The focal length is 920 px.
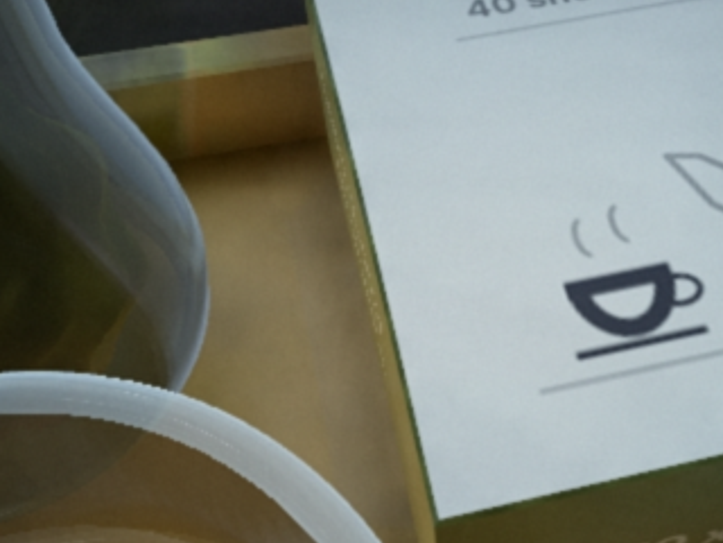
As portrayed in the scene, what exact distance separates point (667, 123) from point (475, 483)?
56 mm

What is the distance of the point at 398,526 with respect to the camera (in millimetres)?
139

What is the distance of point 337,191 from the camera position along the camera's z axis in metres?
0.182

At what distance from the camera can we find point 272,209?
18.0 centimetres

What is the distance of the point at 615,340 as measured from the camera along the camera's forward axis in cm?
10.0

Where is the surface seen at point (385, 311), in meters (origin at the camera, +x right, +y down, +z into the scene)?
(0.003, 0.005, 0.106)

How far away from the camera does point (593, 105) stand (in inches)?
4.80

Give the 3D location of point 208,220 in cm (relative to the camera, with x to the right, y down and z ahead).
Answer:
(-2.8, -0.9, 18.0)

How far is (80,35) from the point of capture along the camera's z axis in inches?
8.81

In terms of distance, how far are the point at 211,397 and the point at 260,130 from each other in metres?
0.058

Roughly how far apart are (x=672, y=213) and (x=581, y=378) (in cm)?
2.6

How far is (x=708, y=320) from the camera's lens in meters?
0.101

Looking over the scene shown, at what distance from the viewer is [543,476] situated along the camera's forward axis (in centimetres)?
9.2

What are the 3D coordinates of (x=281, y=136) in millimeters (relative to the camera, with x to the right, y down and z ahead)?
(-15, -26, 190)

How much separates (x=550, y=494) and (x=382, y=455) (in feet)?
0.192

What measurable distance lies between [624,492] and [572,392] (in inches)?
0.47

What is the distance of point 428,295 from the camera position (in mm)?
106
